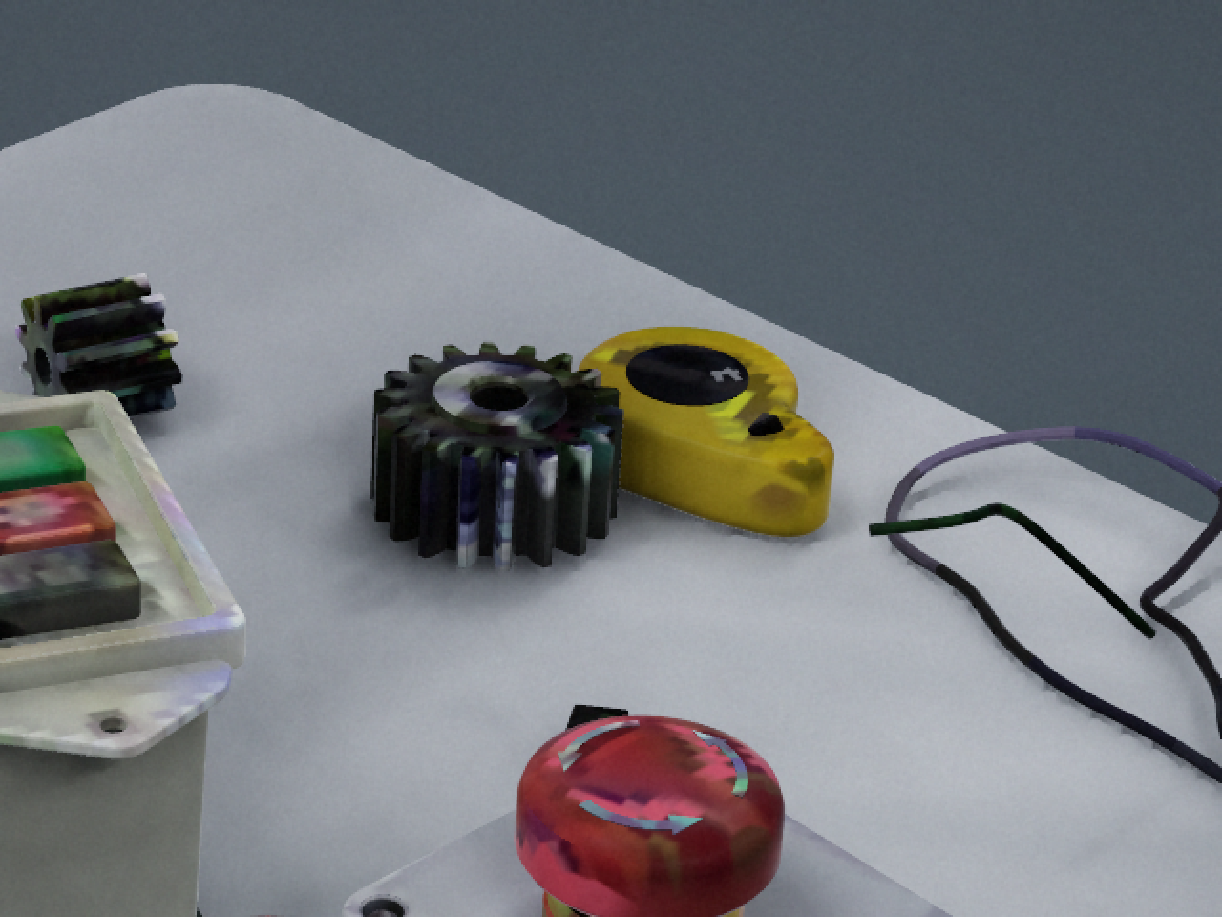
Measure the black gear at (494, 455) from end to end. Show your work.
Physical size ≈ 5.0 cm
Endpoints: (372, 450), (620, 462)
Size in the image = √((620 − 372)² + (462 − 450)²) = 248 px
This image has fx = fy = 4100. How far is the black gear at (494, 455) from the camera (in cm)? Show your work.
Distance = focal length × physical size ÷ size in the image = 4100 × 5.0 ÷ 248 = 82.7 cm
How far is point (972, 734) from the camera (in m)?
0.777
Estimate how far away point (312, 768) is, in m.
0.755
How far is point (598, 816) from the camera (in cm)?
58.9
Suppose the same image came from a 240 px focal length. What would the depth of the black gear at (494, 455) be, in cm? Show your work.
Distance = focal length × physical size ÷ size in the image = 240 × 5.0 ÷ 248 = 4.8 cm
